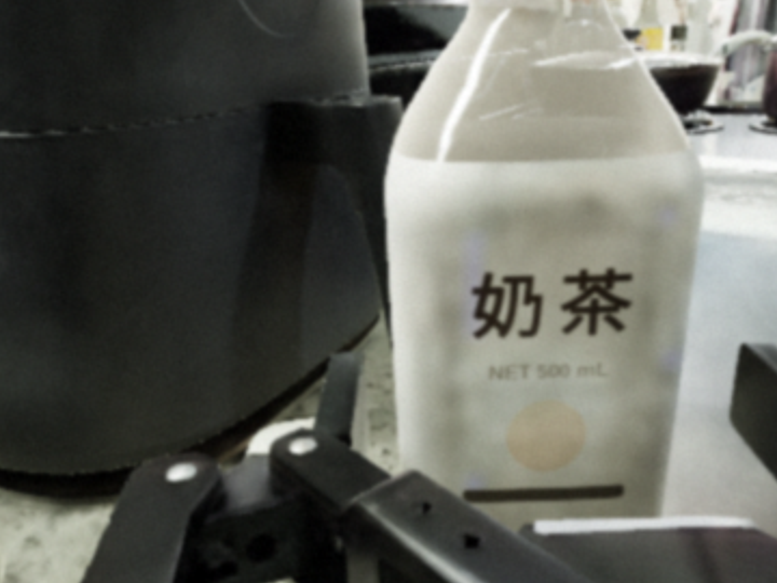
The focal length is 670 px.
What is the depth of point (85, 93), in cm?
23.3
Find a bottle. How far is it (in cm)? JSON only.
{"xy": [557, 378], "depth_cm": 12.3}
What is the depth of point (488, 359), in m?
0.121
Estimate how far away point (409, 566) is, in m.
0.083
